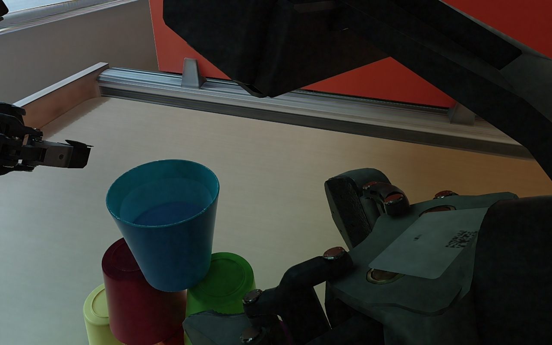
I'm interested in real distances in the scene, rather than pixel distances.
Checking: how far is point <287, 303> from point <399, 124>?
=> 77.4 cm
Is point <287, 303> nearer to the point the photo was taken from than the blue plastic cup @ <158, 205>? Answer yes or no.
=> yes
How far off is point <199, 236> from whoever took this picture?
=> 23.2 cm
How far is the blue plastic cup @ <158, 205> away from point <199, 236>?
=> 6.5 cm
